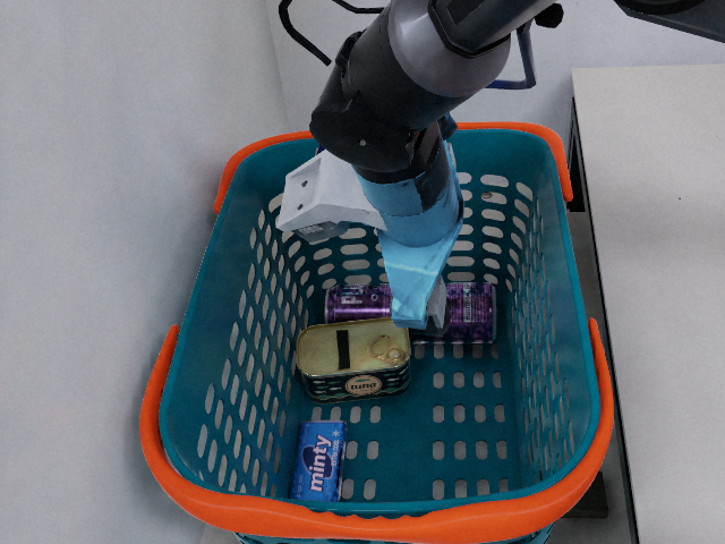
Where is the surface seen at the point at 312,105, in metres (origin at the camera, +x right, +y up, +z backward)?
(-0.056, 0.186, -0.871)

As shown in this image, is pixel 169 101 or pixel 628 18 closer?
pixel 169 101

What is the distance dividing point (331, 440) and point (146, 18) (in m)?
0.357

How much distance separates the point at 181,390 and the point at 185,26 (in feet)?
0.901

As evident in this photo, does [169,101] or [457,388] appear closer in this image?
[169,101]

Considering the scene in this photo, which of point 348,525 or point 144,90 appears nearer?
point 348,525

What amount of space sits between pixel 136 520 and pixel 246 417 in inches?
4.28

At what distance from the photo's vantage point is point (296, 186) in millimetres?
561

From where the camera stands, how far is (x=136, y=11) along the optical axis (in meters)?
0.498

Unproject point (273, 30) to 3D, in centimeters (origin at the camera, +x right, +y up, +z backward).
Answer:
(-9.3, 25.3, -81.3)

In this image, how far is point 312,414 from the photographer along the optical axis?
27.36 inches

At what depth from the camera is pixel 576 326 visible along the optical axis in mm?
469

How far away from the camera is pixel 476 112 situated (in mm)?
854

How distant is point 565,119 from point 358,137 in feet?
1.664

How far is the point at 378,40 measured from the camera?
0.348m

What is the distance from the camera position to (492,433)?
659 mm

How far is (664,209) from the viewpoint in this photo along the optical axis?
630 millimetres

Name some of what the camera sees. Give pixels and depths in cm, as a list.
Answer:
- blue mint tin [322,436]: 65.6 cm
- teal basket [218,307]: 55.1 cm
- tin can [350,353]: 67.9 cm
